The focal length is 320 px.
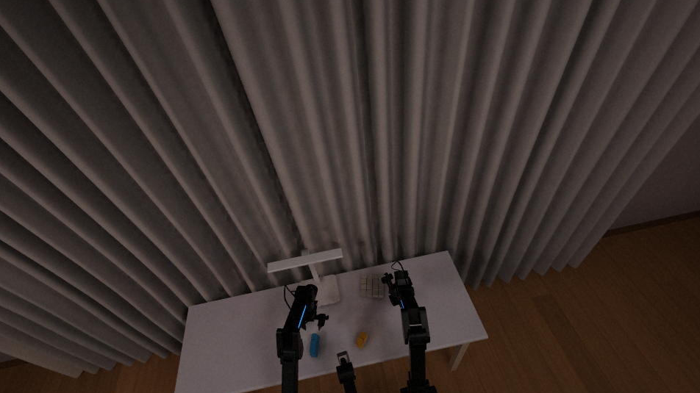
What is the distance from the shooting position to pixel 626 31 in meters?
1.11

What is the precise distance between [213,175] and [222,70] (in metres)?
0.40

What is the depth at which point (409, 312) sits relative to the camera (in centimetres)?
111.9

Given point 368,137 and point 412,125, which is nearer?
point 412,125

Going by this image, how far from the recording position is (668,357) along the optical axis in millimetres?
2033

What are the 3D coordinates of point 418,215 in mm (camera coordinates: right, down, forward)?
(372, 103, 1752)

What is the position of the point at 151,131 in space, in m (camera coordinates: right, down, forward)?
(-0.649, -0.211, 1.019)

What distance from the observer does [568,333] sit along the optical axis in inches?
85.68

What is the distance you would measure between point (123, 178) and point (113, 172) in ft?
0.16

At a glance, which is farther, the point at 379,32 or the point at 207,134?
the point at 207,134

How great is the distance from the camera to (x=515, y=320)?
7.434 ft

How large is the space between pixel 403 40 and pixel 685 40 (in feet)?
3.48

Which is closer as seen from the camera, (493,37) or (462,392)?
(493,37)

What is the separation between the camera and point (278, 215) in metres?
1.46

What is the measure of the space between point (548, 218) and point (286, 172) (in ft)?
5.30

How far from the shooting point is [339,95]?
1073mm

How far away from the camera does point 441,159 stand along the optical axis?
1372 mm
